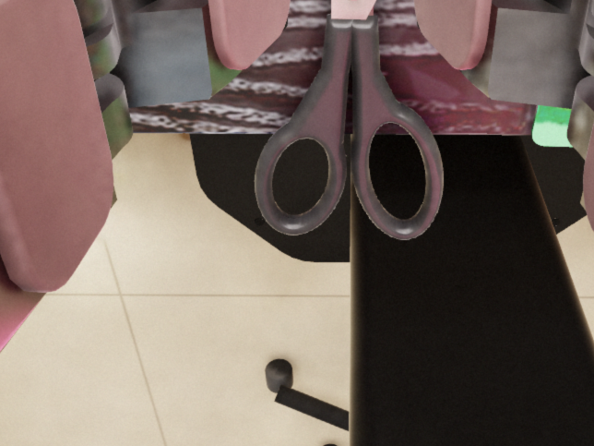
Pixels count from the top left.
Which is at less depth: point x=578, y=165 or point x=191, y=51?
It looks like point x=191, y=51 is nearer.
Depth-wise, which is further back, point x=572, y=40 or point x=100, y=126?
I'd go with point x=572, y=40.
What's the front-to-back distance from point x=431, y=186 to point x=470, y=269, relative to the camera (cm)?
My estimate is 19.4 centimetres.
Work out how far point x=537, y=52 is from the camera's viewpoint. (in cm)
Its depth is about 10.4 centimetres.
